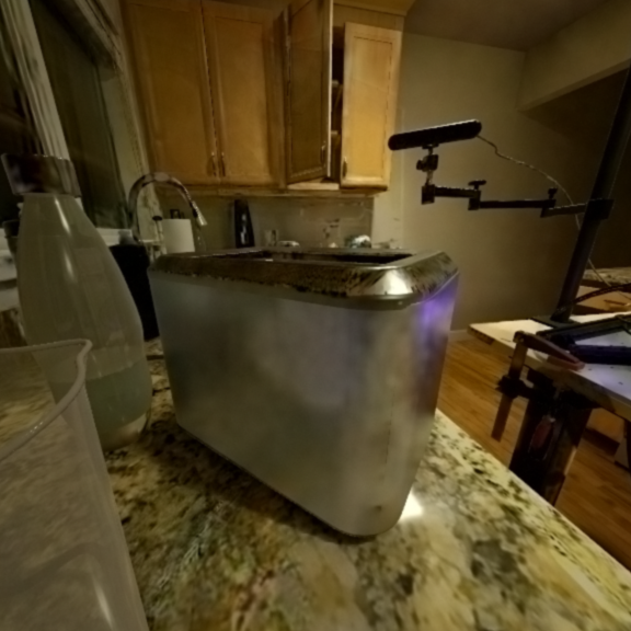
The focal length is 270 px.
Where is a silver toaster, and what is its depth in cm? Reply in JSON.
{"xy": [334, 332], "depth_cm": 14.8}
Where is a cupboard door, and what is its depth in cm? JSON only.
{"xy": [363, 164], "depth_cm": 176.1}
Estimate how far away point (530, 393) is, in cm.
51.3
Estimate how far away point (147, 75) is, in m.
1.376
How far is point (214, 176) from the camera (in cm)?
158.0
